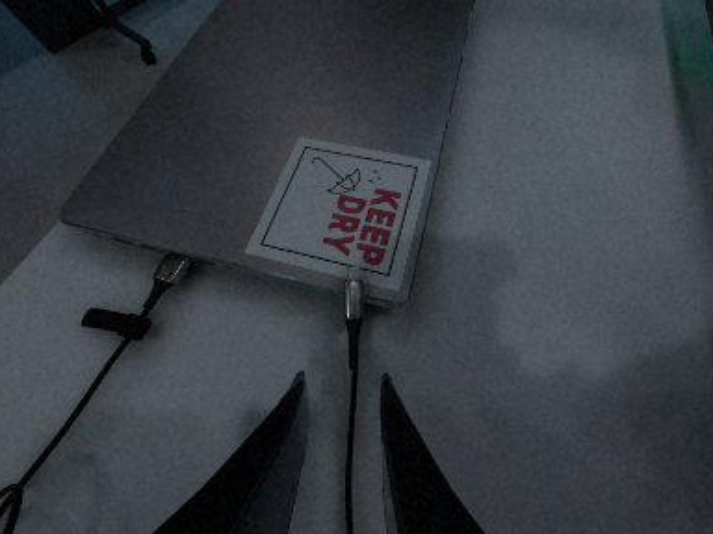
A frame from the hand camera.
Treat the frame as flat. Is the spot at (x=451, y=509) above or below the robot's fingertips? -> In the frame, the spot at (x=451, y=509) is below the robot's fingertips.
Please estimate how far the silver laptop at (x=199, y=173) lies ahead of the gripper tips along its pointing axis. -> About 12.2 centimeters along the axis.
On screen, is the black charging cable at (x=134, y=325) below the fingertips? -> No.
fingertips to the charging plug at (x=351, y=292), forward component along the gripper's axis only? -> 5.4 centimeters more.
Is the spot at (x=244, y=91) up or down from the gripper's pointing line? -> In the gripper's frame, the vertical direction toward the spot at (x=244, y=91) is up.
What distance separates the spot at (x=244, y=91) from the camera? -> Maybe 22.3 centimeters.
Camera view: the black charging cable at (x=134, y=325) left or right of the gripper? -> Pretty sure it's left.
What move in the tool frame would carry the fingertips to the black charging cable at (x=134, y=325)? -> Move the gripper 12.0 centimeters to the left, 1.4 centimeters down and 5.6 centimeters forward.
